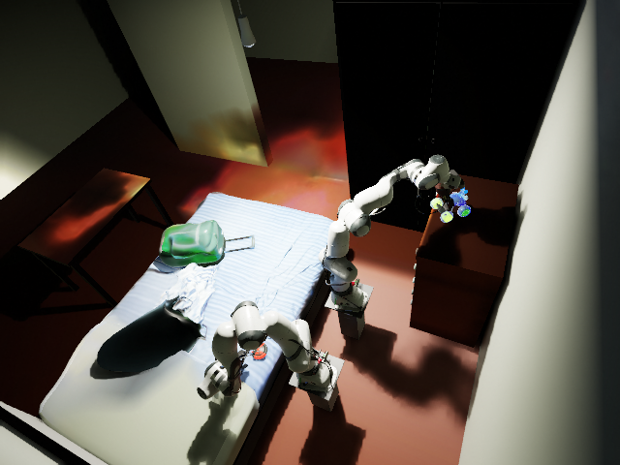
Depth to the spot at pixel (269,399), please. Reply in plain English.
The depth is 7.3 feet.
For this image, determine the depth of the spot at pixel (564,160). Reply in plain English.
It's about 4.3 feet away.
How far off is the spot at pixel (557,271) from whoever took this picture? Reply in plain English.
Maybe 3.4 feet.
